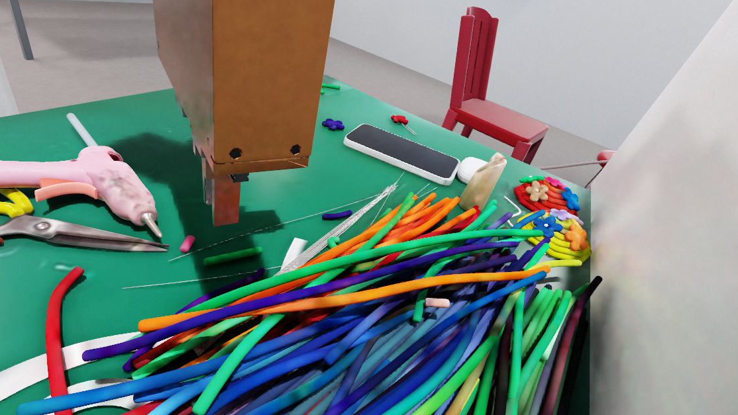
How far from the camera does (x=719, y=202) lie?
0.249m

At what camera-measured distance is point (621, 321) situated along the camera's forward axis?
282 millimetres

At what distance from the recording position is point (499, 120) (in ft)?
5.520

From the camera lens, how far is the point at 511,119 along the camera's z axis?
1.742 m

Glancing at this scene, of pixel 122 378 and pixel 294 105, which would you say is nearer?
pixel 294 105

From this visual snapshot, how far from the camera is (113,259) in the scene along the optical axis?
0.267 meters

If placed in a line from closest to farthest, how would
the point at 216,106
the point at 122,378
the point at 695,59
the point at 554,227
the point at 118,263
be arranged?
the point at 216,106
the point at 122,378
the point at 118,263
the point at 554,227
the point at 695,59

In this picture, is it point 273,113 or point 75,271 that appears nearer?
point 273,113

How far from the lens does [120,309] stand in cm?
23.7

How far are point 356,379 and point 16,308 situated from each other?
0.209 m

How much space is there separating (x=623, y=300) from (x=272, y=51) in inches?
12.31

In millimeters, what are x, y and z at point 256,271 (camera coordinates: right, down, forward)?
(-88, 49, 287)

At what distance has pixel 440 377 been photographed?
8.00 inches

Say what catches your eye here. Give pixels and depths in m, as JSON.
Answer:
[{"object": "pink glue gun", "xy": [95, 169], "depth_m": 0.302}, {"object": "long orange pipe cleaner", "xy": [459, 279], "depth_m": 0.249}]

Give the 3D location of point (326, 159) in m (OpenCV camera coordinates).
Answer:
(-0.053, -0.060, 0.462)

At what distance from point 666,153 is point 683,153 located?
0.128ft

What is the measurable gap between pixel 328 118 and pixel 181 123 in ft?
0.673

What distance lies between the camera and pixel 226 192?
9.25 inches
